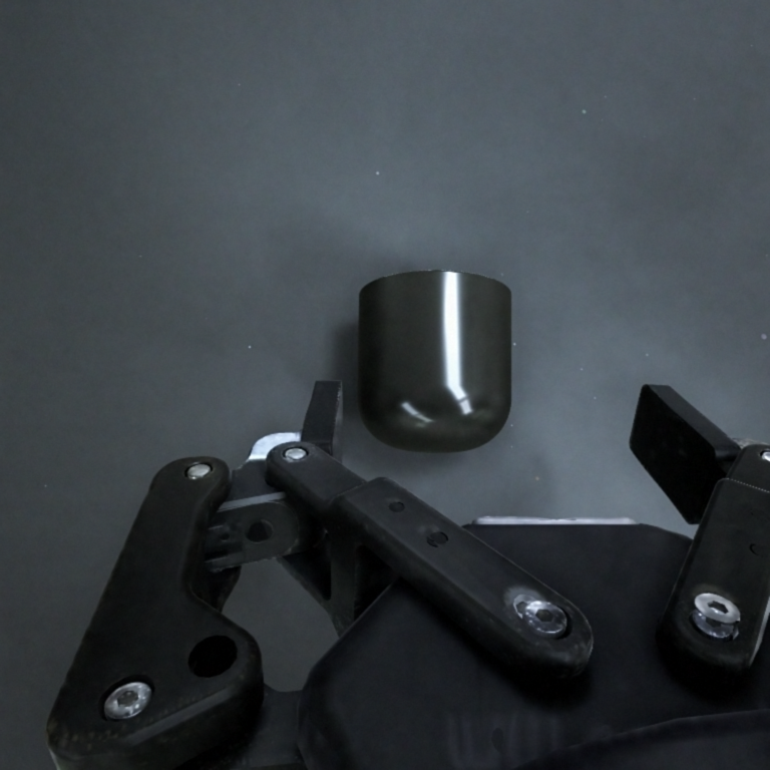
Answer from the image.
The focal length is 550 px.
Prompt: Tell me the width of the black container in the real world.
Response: About 48 millimeters, judging by the image.

